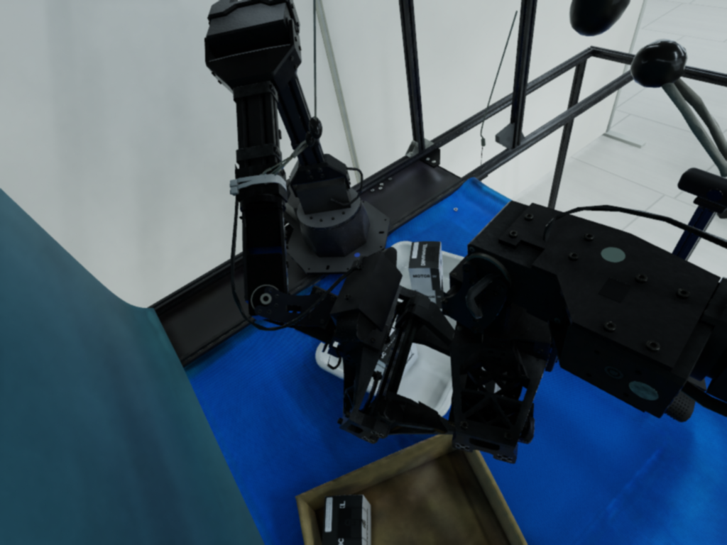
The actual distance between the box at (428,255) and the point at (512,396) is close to thirty-six centimetres.
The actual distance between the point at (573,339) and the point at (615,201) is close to one hundred ninety-four centimetres.
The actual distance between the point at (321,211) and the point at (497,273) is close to fifty-seven centimetres.
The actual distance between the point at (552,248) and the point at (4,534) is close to thirty-five centimetres.
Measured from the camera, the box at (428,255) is sixty-four centimetres away.
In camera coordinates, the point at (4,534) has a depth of twenty-four centimetres.
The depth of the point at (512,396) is twenty-nine centimetres.
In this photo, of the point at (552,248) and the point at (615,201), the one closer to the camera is the point at (552,248).
